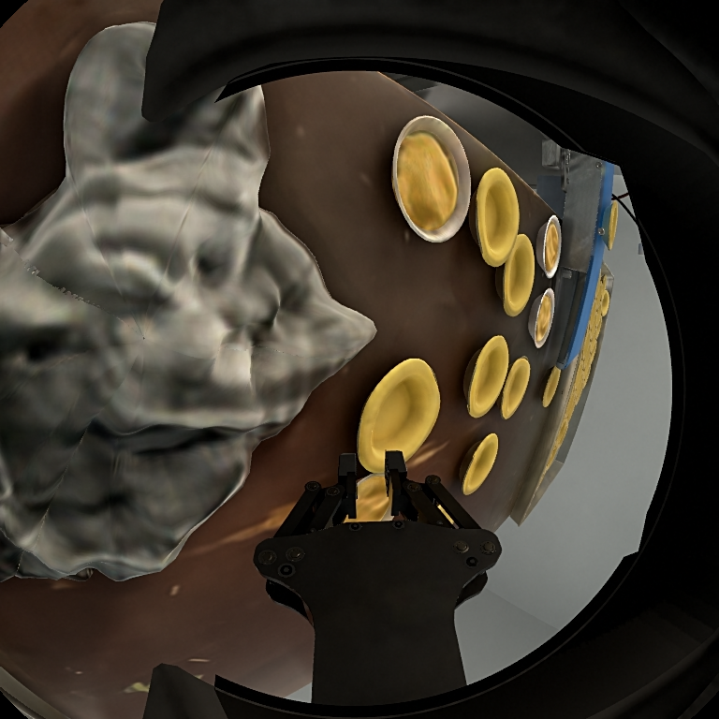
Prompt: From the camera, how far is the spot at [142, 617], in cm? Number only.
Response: 12.4

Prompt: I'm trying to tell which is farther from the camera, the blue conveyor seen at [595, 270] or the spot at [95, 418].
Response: blue conveyor seen at [595, 270]

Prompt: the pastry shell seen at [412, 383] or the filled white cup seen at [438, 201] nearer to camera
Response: filled white cup

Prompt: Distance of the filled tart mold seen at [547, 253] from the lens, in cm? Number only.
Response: 32.3

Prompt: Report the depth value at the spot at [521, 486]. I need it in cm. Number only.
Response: 65.0

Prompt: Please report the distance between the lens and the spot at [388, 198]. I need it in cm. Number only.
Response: 16.7

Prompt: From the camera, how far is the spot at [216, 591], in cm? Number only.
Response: 15.8

